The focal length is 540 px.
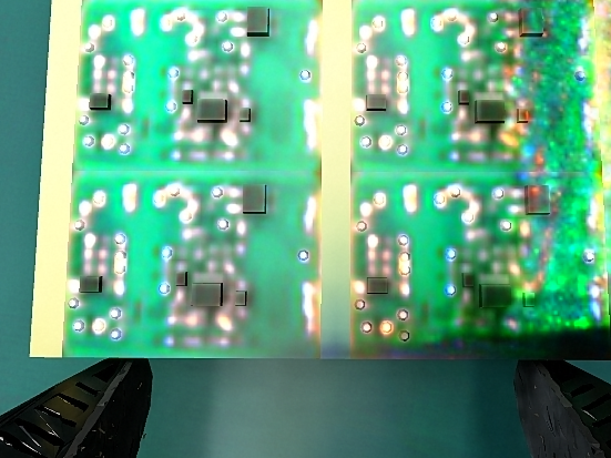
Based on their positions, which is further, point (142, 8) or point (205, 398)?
point (205, 398)

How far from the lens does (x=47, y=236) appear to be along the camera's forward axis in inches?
3.58

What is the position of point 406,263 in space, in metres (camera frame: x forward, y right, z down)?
(0.088, 0.016, 0.006)

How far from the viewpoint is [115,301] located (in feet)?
0.29

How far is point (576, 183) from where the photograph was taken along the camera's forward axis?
0.288ft

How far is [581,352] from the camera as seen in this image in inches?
3.34

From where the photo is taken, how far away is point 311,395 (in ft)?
0.47

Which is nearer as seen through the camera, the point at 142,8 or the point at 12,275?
the point at 142,8

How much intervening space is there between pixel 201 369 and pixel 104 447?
65mm

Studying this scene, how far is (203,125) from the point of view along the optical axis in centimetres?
9.2

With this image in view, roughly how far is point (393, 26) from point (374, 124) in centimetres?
1.8

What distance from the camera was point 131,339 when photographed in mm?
89

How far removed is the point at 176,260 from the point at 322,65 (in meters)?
0.04

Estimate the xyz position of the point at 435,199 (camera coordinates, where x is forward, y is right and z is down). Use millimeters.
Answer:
(88, 21, -5)

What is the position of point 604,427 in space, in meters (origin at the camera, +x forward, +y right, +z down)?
(0.072, 0.040, 0.027)

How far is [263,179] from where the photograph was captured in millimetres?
90

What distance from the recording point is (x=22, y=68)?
0.15 meters

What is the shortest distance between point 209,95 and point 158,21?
0.02m

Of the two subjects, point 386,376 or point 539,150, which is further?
point 386,376

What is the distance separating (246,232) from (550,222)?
0.05 metres

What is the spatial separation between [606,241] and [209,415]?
104 millimetres
